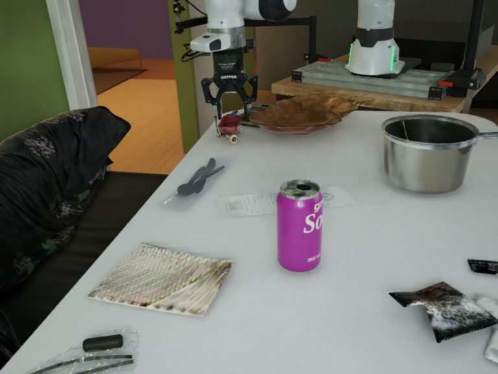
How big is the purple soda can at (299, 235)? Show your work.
Real span: about 13.1 cm
Endpoints: (299, 180), (299, 272)
Span in the image = 272 - 180 = 92 px
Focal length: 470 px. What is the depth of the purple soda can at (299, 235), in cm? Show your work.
Depth = focal length * real span / span in the image = 470 * 13.1 / 92 = 66.9 cm
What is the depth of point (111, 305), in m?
0.627
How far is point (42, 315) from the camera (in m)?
0.933
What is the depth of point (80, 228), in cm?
124.1
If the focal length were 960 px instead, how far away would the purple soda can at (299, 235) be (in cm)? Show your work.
Depth = focal length * real span / span in the image = 960 * 13.1 / 92 = 136.7 cm
